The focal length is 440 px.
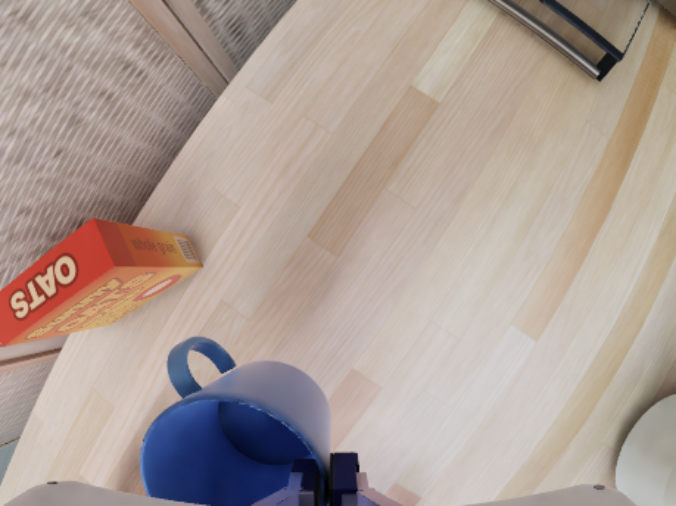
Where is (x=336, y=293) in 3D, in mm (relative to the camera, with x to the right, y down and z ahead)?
(-1, 38, 417)

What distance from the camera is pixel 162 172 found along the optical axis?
47.2 centimetres

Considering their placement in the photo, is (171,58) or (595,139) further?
(595,139)

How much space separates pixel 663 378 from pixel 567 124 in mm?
310

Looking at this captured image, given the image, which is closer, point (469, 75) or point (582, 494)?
point (582, 494)

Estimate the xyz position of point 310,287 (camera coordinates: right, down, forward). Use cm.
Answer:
(-2.7, 3.3, 41.8)

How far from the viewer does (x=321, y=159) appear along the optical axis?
421mm

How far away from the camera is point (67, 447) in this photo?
16.85 inches

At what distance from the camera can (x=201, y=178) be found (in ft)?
1.400

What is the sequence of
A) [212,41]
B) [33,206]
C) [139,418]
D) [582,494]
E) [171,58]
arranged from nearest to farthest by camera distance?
1. [582,494]
2. [33,206]
3. [171,58]
4. [212,41]
5. [139,418]

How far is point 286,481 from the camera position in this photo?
0.245 metres

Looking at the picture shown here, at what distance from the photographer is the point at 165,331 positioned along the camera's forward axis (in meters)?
0.424

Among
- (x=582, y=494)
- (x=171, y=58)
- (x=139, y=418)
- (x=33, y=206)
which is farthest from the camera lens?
(x=139, y=418)

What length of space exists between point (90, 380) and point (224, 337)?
17.6 centimetres

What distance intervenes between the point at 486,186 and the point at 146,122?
33.8 cm

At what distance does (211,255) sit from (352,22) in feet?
0.934

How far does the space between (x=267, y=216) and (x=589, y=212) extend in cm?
33.1

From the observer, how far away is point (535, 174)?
40.9cm

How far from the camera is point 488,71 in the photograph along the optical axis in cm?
41.4

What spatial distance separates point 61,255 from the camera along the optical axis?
258mm

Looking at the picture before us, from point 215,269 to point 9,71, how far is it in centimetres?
26.7

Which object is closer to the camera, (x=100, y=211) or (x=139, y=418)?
(x=100, y=211)

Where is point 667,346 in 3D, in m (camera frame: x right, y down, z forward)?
(0.372, 0.113, 0.395)
